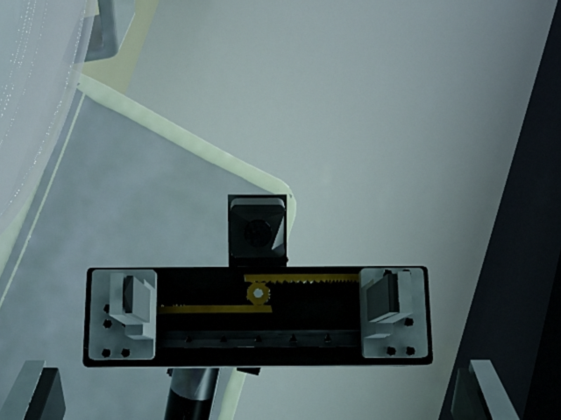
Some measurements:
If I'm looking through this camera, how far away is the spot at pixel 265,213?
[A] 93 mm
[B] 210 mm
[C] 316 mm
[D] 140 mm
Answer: C
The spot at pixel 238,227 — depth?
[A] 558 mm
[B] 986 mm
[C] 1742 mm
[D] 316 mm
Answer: D
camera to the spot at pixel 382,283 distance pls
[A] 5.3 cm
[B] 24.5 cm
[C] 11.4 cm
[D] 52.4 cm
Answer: B
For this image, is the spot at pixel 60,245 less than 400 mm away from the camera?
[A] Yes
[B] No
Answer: B
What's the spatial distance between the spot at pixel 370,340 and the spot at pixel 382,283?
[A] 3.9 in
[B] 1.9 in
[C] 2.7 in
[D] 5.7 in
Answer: C
